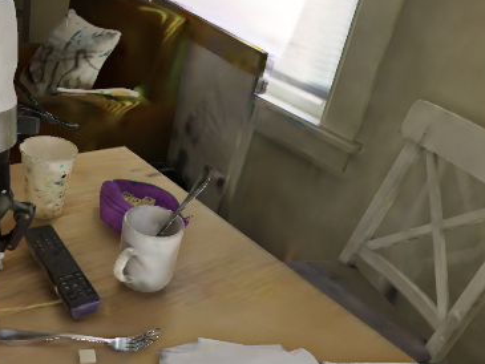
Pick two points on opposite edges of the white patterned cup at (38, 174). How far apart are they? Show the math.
Real size ≈ 7.0 cm
Edge pixels: (22, 170), (67, 183)
Size in the image = sqrt((67 - 22)^2 + (183 - 170)^2) = 47 px
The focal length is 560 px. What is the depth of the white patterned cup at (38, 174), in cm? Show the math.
Depth = focal length * real size / size in the image = 560 * 7.0 / 47 = 83.4 cm
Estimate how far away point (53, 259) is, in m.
0.774
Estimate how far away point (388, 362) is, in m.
0.747
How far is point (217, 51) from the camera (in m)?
1.994
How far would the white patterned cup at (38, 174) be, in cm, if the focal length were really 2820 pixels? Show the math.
Depth = focal length * real size / size in the image = 2820 * 7.0 / 47 = 420.0 cm
